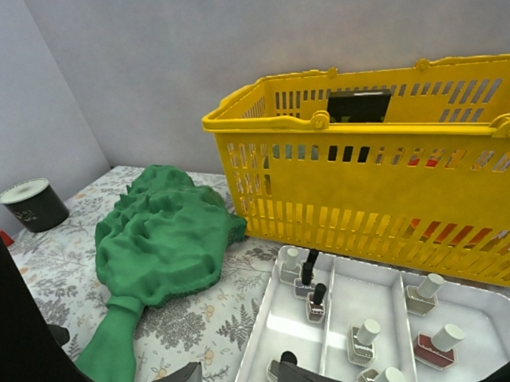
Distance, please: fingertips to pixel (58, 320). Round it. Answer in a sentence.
That's about 38 centimetres.
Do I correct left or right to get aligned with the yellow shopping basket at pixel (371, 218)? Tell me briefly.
Easy: right.
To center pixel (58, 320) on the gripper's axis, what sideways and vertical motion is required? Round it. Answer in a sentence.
The in-plane displacement from the gripper axis to pixel (58, 320) amounts to 27 centimetres to the left and 16 centimetres down.
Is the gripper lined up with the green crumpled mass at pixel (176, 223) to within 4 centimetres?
no
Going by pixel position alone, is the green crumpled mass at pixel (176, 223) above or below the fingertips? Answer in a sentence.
The green crumpled mass at pixel (176, 223) appears above the fingertips in the picture.
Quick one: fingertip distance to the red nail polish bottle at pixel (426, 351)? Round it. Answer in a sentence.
It measures 26 centimetres.
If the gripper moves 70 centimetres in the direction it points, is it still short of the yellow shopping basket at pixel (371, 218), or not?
no
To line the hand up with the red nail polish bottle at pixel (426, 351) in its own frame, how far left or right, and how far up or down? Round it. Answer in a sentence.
Shift 21 centimetres to the right and 11 centimetres down.
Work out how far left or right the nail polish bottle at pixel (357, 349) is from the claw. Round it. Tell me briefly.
14 centimetres to the right, roughly.
